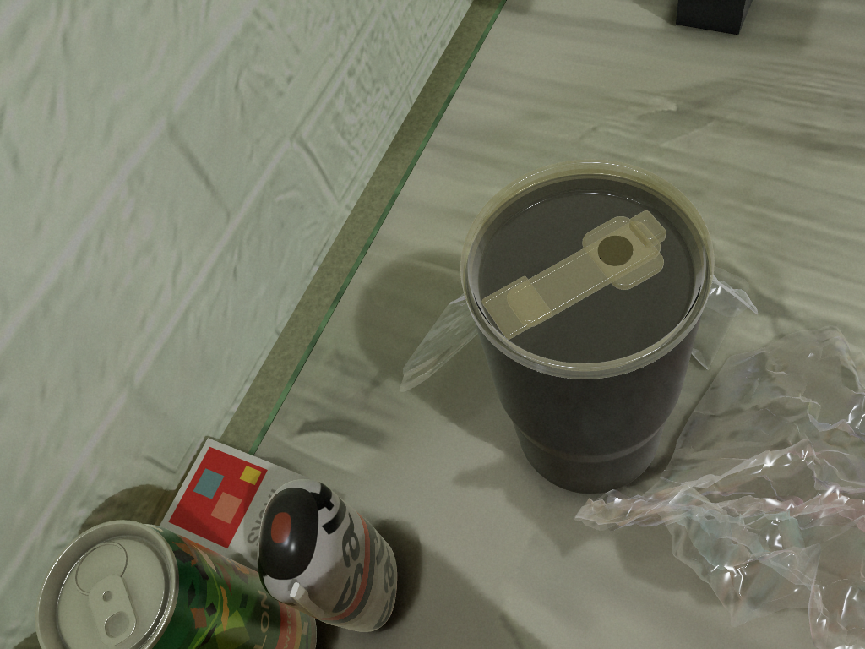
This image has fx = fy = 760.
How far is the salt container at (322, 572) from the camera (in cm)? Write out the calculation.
Real size ≈ 4.5 cm
Opposite edges: (304, 612), (353, 508)
Size in pixels = √((353 - 304)² + (612 - 508)²) = 115 px
Distance from the camera = focal length × real size / size in pixels = 760 × 4.5 / 115 = 29.7 cm
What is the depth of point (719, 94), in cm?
48.9
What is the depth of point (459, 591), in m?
0.38
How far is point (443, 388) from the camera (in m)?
0.43
